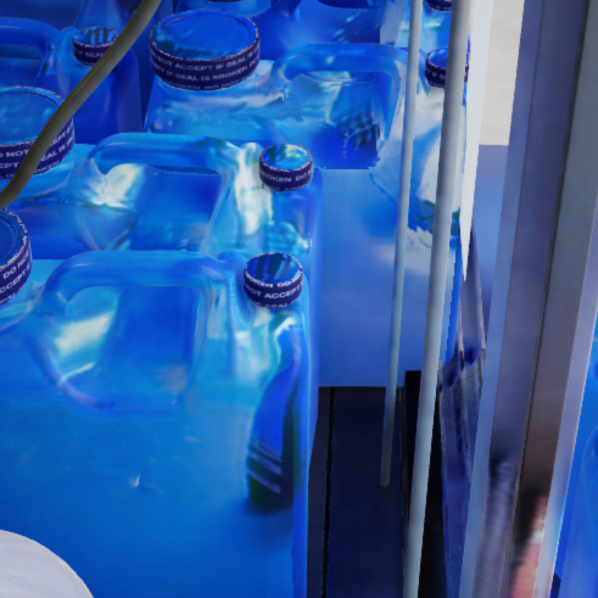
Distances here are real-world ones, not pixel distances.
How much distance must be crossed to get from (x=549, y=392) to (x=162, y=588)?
26.10 inches

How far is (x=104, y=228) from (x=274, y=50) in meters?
0.38

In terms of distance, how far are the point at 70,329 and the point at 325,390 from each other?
0.53 metres

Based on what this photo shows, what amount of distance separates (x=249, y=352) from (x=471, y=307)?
62.5 centimetres

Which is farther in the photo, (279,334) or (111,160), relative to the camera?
(111,160)

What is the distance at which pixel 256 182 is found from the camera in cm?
129.2

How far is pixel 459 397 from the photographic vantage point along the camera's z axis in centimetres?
156.7

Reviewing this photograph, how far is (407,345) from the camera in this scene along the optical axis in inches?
62.04

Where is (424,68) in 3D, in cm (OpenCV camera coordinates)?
(13.4, -24.6, 147.8)

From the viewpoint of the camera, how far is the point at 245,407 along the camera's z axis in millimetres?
1126

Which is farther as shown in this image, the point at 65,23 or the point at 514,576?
the point at 65,23

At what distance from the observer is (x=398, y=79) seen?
1.45 meters

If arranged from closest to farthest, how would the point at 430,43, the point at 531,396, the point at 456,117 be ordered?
the point at 531,396, the point at 456,117, the point at 430,43

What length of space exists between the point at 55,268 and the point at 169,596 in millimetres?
315

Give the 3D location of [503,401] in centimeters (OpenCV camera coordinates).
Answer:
(10.4, 5.2, 70.4)

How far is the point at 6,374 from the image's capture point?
3.668 feet

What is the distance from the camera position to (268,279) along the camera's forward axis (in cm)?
114.1

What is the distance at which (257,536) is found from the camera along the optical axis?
1.22m

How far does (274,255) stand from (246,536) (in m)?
0.25

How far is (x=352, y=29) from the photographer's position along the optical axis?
5.483 feet

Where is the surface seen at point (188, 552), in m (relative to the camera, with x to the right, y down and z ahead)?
(-0.098, 0.223, 1.226)

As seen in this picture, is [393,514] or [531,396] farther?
[393,514]

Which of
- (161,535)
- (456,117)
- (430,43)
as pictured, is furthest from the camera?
(430,43)
